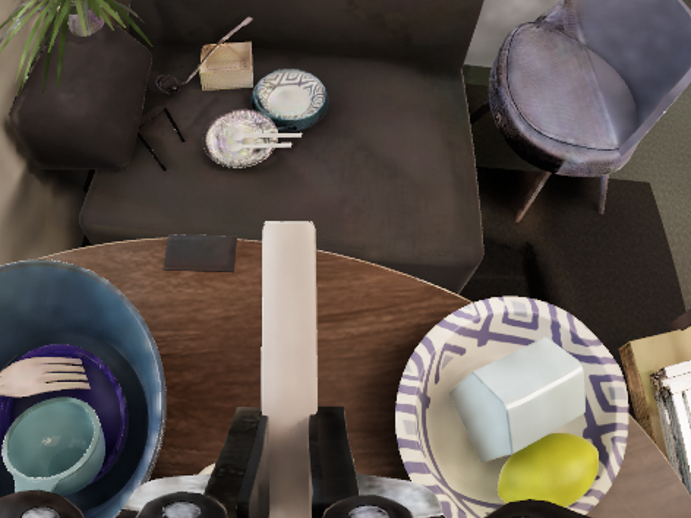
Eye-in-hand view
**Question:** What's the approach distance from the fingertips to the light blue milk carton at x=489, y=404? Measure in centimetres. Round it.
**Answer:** 15cm

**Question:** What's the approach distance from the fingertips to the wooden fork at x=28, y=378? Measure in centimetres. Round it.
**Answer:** 17cm

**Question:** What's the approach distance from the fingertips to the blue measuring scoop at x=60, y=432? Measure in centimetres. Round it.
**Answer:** 18cm

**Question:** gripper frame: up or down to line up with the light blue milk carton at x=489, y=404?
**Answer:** down

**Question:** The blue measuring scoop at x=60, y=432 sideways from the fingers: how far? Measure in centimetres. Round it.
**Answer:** left 15cm

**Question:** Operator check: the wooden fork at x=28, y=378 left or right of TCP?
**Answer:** left

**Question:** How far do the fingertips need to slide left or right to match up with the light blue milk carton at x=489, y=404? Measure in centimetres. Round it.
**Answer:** right 10cm

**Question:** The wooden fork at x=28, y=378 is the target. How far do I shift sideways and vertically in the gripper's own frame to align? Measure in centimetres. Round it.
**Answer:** left 17cm / down 6cm

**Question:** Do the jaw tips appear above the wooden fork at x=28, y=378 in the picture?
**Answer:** no

